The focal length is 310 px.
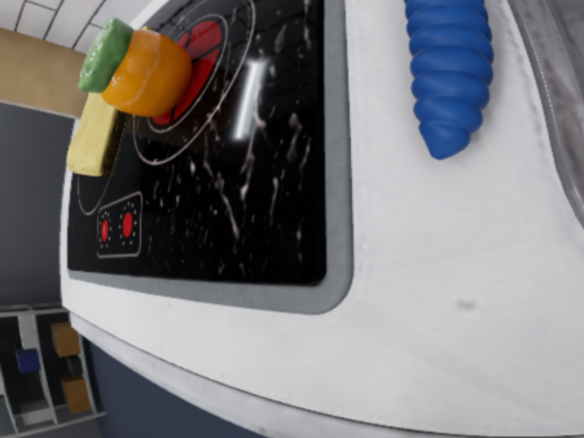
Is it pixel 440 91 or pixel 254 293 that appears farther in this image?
pixel 254 293

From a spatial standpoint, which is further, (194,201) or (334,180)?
(194,201)

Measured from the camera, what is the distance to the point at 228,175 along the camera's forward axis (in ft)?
0.336

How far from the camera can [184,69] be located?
0.120 metres

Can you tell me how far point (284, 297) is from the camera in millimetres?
86

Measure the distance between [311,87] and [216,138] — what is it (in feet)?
0.134

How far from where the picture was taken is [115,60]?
0.097m

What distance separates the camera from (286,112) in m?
0.090

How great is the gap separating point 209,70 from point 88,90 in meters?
0.053

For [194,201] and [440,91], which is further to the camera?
[194,201]

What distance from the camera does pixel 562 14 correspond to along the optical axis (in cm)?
8.2

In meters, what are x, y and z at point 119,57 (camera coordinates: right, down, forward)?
(-0.070, -0.064, 0.098)

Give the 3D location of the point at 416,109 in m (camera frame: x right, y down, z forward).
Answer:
(0.026, -0.025, 0.061)

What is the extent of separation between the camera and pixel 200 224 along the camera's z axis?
109 millimetres

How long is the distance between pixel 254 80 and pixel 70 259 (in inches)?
9.38

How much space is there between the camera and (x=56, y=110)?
0.242m

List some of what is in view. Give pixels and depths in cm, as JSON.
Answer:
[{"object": "spoon", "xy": [453, 51], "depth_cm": 5.2}, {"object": "yellow cloth", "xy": [96, 132], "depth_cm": 19.0}]

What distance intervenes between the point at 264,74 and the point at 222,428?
1572mm
